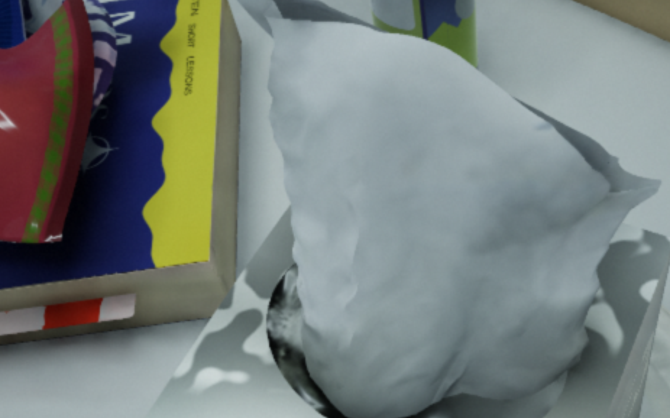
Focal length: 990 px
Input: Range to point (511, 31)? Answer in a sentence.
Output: That's 0.534m.
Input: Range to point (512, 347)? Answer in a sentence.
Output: That's 0.245m.
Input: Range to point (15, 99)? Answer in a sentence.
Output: That's 0.369m.
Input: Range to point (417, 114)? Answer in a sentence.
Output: That's 0.189m.
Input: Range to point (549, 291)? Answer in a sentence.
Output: That's 0.235m.
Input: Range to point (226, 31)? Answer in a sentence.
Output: That's 0.517m.
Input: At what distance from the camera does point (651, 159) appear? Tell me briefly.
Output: Depth: 0.464m.
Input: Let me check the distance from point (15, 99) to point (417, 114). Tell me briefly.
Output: 0.227m or so.
